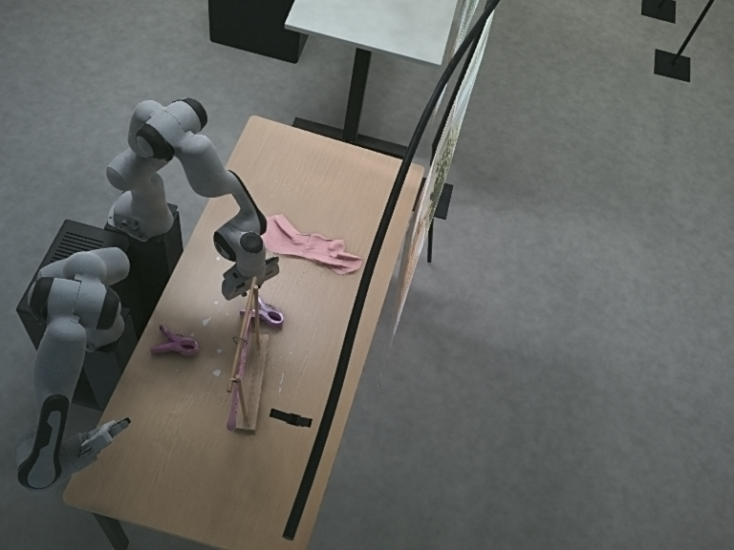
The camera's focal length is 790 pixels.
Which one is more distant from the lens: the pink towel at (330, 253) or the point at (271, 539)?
pink towel at (330, 253)
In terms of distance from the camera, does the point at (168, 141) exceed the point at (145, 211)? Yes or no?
no
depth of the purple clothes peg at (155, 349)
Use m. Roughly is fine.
2.5
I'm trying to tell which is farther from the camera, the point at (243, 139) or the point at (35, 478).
point at (243, 139)
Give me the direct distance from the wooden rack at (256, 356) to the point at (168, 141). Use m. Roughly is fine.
0.8
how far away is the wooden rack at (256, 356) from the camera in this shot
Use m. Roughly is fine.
2.6
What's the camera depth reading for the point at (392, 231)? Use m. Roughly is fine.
2.9
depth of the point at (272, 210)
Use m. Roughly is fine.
2.9
